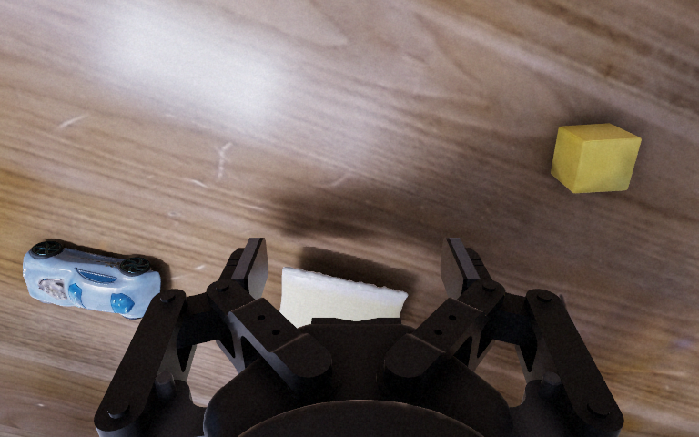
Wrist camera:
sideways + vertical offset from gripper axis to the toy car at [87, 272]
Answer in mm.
left: 142 mm and down: 19 mm

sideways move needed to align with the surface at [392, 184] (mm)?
right: 20 mm

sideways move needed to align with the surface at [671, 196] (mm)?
right: 168 mm

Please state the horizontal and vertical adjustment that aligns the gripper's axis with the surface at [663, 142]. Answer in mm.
right: 153 mm and up: 48 mm

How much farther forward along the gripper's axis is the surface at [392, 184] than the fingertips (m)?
about 0.021 m

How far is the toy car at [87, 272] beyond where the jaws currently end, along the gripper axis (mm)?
about 6 mm

